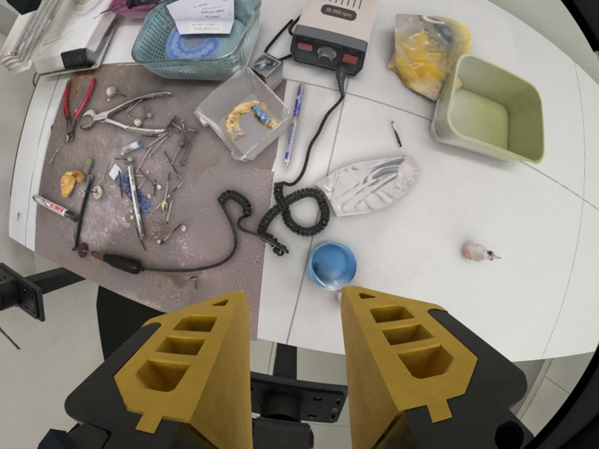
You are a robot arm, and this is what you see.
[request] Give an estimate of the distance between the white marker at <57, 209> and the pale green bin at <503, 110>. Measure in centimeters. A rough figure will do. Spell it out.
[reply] Eighty-two centimetres.
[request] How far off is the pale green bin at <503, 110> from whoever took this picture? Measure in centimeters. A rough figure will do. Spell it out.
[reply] Thirty-four centimetres.
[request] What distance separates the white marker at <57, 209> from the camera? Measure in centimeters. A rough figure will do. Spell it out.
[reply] Thirty-four centimetres.
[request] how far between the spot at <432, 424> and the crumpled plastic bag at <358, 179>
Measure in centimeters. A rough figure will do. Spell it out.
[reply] Thirty-two centimetres.
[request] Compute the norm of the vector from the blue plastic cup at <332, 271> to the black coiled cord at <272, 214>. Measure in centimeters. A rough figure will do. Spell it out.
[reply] Eleven centimetres.
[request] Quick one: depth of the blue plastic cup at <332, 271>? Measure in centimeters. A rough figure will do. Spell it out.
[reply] Thirty-six centimetres.
